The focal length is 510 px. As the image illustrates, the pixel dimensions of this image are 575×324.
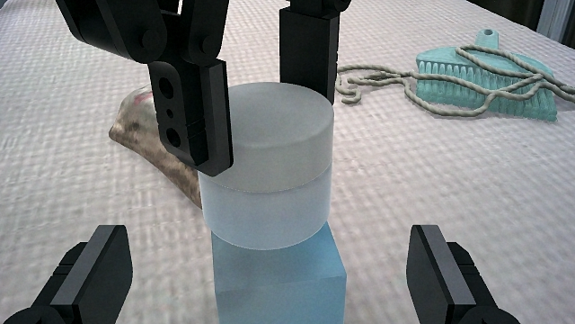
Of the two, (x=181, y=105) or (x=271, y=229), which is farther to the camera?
(x=271, y=229)

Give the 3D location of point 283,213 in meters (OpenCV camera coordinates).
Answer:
(-0.001, 0.018, 0.174)

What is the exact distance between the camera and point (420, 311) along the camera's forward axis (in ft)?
0.47

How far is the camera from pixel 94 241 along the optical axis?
141 mm

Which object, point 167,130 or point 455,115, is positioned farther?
point 455,115

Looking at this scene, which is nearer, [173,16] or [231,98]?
[173,16]

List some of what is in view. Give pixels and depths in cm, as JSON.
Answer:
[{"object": "pale round jar", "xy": [285, 229], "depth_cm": 17.8}, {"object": "beige twisted cord", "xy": [560, 90], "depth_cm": 41.7}]

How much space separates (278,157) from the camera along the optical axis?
0.16 meters

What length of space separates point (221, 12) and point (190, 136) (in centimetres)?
3.7

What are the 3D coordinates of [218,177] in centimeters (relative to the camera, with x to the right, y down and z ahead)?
(-2.3, 0.5, 17.1)

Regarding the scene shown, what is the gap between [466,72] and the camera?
1.543ft

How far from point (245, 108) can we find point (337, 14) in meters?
0.05

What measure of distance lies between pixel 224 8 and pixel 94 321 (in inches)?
3.42

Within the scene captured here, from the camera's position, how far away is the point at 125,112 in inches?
14.95

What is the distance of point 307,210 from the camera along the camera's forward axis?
7.05 inches

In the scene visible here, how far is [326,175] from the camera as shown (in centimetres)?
18.1

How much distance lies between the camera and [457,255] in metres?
0.14
